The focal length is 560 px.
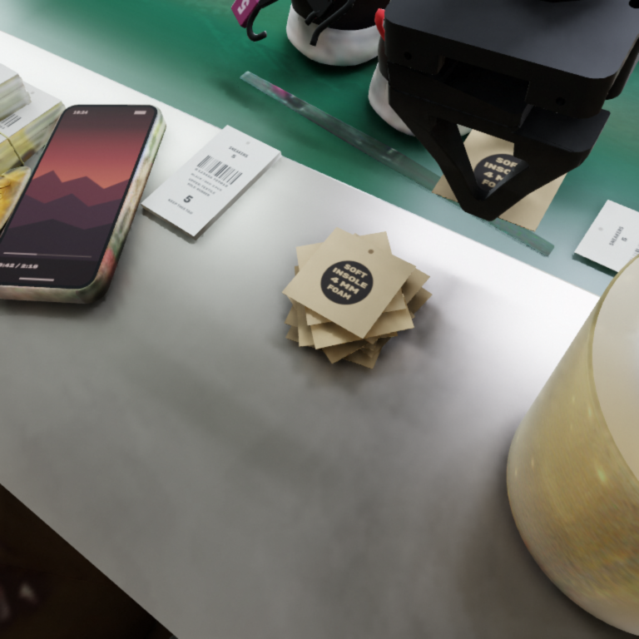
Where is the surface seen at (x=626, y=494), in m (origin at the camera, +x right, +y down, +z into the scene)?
(0.075, 0.043, 0.137)

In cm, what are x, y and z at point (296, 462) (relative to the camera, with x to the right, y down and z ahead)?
(-1.1, 6.6, 25.7)

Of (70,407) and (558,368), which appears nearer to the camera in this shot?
(558,368)

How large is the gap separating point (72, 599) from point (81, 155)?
1.722 ft

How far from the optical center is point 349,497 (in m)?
0.247

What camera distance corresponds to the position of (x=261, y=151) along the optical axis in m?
0.353

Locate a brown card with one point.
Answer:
[344, 269]

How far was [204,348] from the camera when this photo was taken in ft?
0.958

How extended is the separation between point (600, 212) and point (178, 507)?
284 mm

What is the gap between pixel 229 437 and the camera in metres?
0.267

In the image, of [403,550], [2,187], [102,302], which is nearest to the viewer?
[403,550]

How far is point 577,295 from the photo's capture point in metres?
0.286

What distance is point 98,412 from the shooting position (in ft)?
0.918

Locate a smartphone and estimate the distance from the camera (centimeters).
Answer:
[107,151], 35.3 centimeters

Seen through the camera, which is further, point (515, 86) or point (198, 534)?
point (198, 534)

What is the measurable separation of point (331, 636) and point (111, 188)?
0.268 metres

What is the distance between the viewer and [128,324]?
30.4 cm

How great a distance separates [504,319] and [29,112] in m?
0.329

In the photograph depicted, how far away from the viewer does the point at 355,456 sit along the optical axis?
0.840ft
